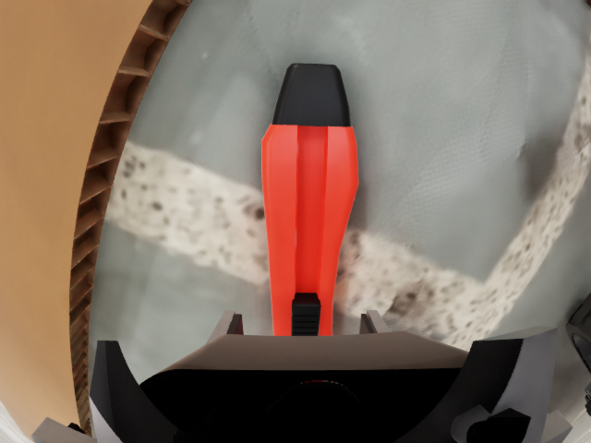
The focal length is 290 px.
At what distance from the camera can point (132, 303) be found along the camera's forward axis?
14.1 cm

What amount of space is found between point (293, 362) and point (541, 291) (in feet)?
0.698

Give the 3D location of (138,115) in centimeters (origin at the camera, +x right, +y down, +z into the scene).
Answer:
(-6.7, -4.5, 10.3)

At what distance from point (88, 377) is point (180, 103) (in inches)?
9.43

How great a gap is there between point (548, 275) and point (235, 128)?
0.681ft

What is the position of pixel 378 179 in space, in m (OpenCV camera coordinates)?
(0.034, -0.017, 0.114)

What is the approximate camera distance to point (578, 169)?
108mm

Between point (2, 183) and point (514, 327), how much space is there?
12.66 inches

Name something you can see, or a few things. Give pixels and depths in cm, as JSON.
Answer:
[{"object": "red utility knife", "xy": [304, 169], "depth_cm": 10.2}]

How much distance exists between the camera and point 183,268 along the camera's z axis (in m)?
0.131

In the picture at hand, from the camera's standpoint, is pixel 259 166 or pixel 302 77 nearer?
pixel 302 77

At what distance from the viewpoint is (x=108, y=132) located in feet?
0.343

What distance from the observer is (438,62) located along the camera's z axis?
3.73 inches

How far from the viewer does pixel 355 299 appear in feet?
0.451

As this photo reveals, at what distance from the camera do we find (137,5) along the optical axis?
65 mm

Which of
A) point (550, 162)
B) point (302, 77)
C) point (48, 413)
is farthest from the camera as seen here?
point (48, 413)

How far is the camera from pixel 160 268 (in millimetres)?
131

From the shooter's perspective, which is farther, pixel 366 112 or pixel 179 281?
pixel 179 281
